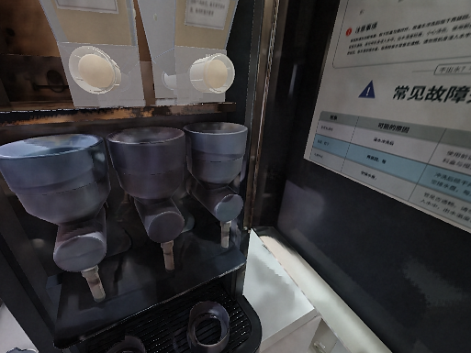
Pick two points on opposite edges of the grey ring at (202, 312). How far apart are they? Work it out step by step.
Actual span ≈ 7.2 cm
Edge pixels: (187, 329), (229, 329)
Span in the image = 229 − 187 = 42 px
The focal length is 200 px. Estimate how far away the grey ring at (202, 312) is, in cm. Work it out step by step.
Distance = focal length × actual span / span in the image = 200 × 7.2 / 42 = 34.3 cm
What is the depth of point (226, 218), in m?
0.264
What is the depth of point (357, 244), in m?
0.190
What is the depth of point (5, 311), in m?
0.424
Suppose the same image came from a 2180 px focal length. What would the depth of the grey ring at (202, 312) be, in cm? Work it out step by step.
Distance = focal length × actual span / span in the image = 2180 × 7.2 / 42 = 373.7 cm
